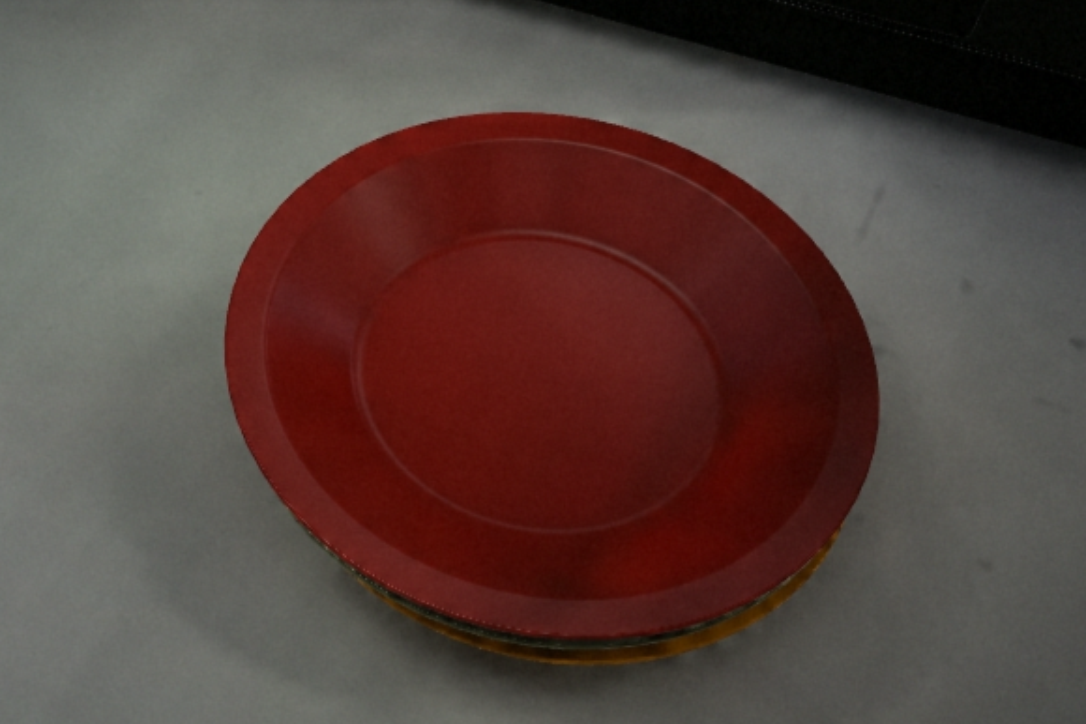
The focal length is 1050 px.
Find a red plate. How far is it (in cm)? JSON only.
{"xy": [650, 324], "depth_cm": 31.3}
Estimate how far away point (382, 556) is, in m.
0.245
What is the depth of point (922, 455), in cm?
31.2
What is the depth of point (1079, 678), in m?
0.269
